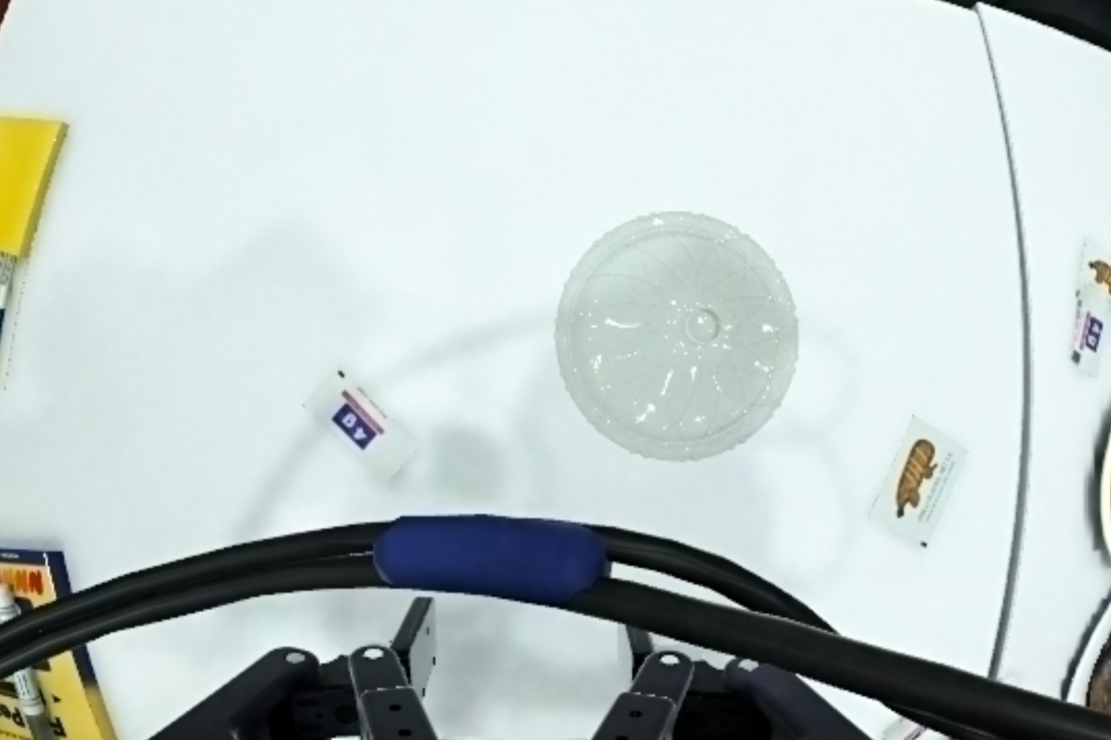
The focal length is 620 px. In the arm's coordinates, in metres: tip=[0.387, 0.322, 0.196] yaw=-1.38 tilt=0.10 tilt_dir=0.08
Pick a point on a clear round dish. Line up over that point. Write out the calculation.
Clear round dish: pixel (651, 309)
Where the gripper would land: (532, 538)
Gap right in the picture ≈ 0.052 m
Gap up in the picture ≈ 0.108 m
Picture right, in the arm's axes = (cos(yaw), sin(yaw)) = (cos(-1.38), sin(-1.38)) = (0.190, -0.982)
Picture up, in the arm's axes = (-sin(yaw), cos(yaw)) = (0.982, 0.190)
Move = gap right × picture right + gap up × picture up = 0.052 × (0.190, -0.982) + 0.108 × (0.982, 0.190) = (0.116, -0.031) m
New position = tip + move = (0.387, 0.322) + (0.116, -0.031) = (0.503, 0.291) m
Distance to move = √(0.116² + (-0.031)²) = 0.120 m
Lined up before moving (within 0.02 m)? 0.120 ≥ 0.02, so no
